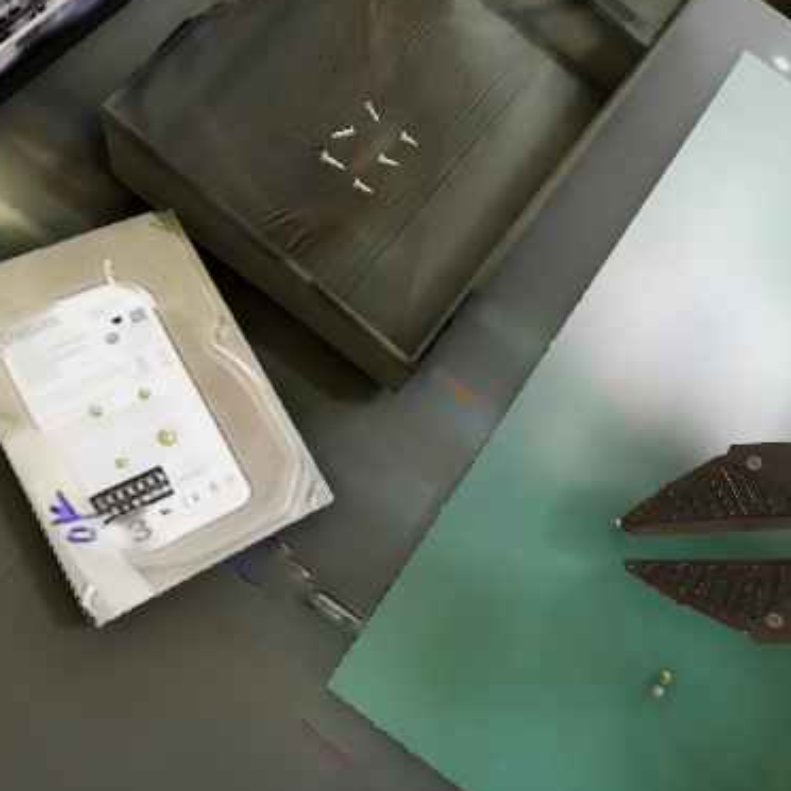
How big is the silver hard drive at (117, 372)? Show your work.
Actual size ≈ 13.9 cm
Edge pixels: (53, 244), (214, 565)
Apparent size = √((214 − 53)² + (565 − 244)²) = 359 px
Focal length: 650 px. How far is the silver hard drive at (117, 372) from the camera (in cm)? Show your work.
Distance from the camera = focal length × actual size / apparent size = 650 × 13.9 / 359 = 25.2 cm
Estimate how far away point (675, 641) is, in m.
0.289
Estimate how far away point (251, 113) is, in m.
0.304
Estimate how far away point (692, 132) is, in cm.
36.7
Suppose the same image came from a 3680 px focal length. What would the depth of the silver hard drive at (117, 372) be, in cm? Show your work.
Distance from the camera = focal length × actual size / apparent size = 3680 × 13.9 / 359 = 142.5 cm
